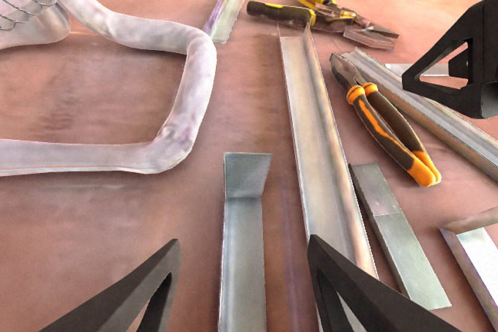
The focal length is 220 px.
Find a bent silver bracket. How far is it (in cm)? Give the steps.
Position in the image: (237, 200)
Edge pixels: (222, 241), (262, 243)
Apparent span = sqrt((262 - 222)**2 + (243 - 241)**2) = 40 px
True span ~ 3.6 cm
Depth = focal length * true span / apparent span = 220 * 3.6 / 40 = 19.8 cm
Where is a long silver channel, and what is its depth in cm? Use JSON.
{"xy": [314, 125], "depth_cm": 26.6}
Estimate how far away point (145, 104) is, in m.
0.29
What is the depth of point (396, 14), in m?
0.40
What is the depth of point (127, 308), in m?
0.06
